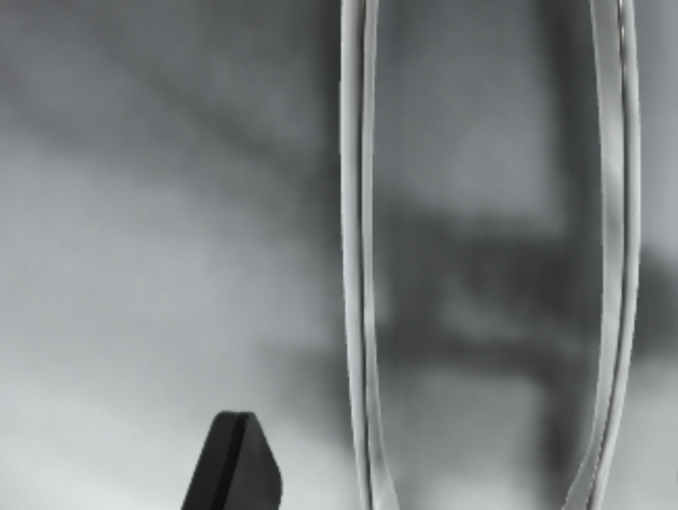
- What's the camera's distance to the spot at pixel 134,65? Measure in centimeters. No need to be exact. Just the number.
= 10
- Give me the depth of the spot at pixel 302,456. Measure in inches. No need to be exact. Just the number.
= 6
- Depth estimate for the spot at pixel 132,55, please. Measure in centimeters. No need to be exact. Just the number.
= 10
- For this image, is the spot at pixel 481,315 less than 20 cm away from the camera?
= Yes
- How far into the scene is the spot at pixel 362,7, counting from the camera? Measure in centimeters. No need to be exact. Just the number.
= 7
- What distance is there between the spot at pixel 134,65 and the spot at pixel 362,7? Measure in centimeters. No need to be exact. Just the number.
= 5
